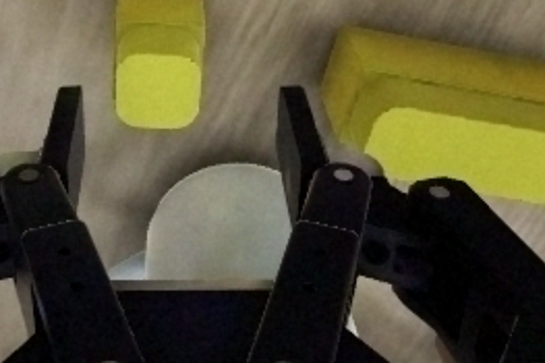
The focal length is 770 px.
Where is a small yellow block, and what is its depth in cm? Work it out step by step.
Position in the image: (158, 15)
Edges: (114, 54), (202, 54)
Span in the image = 202 - 114 = 88 px
Physical span ≈ 2.9 cm
Depth = focal length · physical span / span in the image = 770 · 2.9 / 88 = 25.4 cm
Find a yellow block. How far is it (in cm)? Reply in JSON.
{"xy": [531, 129], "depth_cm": 25.7}
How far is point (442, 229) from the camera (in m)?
0.15
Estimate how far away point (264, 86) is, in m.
0.32
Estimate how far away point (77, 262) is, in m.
0.13
